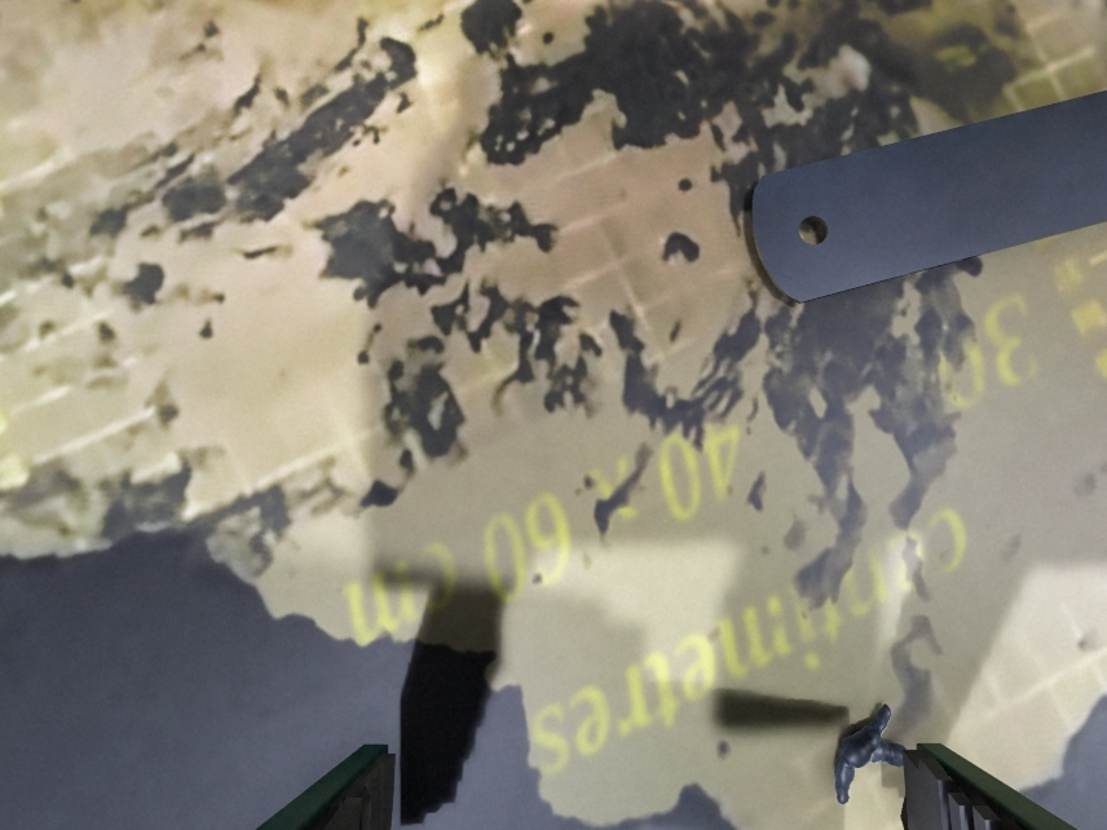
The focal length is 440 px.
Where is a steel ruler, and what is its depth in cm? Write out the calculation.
Pixel: (1089, 151)
Endpoints: (1009, 115), (1040, 239)
Span in the image = √((1040 - 1009)² + (239 - 115)²) = 128 px
Actual span ≈ 2.6 cm
Distance from the camera = focal length × actual span / span in the image = 440 × 2.6 / 128 = 8.9 cm
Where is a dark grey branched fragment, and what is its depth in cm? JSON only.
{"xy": [854, 751], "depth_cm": 7.9}
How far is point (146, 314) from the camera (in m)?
0.082
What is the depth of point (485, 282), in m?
0.085
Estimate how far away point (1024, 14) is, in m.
0.092
